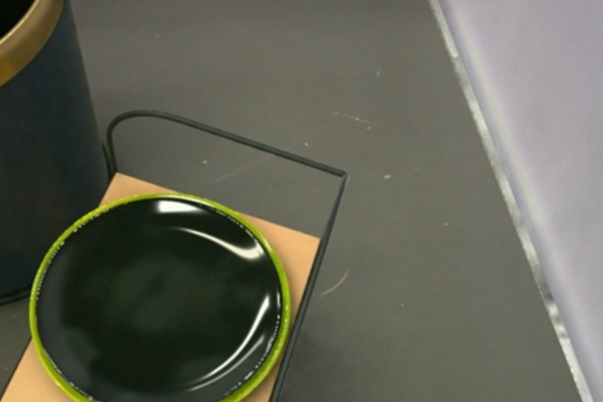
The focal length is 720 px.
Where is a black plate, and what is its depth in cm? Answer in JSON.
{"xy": [102, 296], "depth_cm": 44.8}
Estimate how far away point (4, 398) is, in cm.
42.4
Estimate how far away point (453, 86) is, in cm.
81.5
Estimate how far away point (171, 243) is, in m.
0.472
